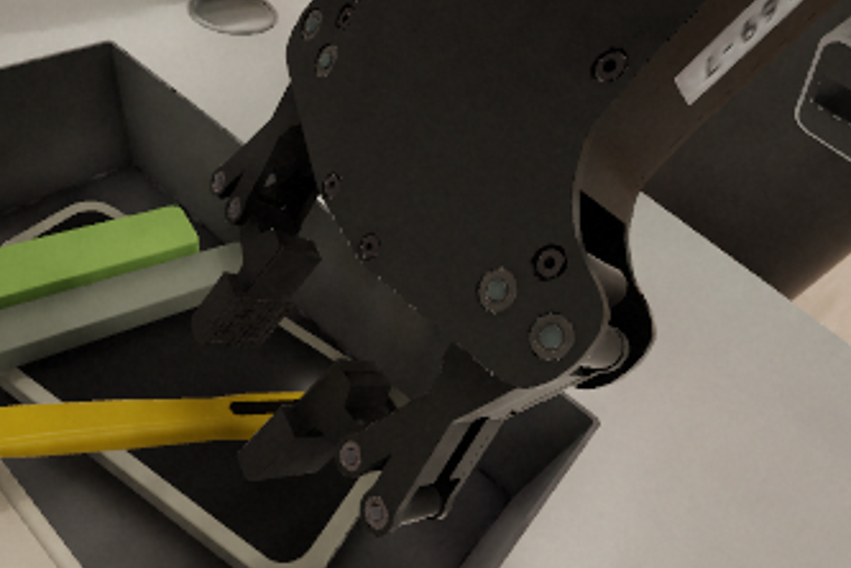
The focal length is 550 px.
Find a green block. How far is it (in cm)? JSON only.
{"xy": [8, 292], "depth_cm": 17.3}
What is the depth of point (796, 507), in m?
0.210
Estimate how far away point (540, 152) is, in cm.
7.4
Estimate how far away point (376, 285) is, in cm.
18.2
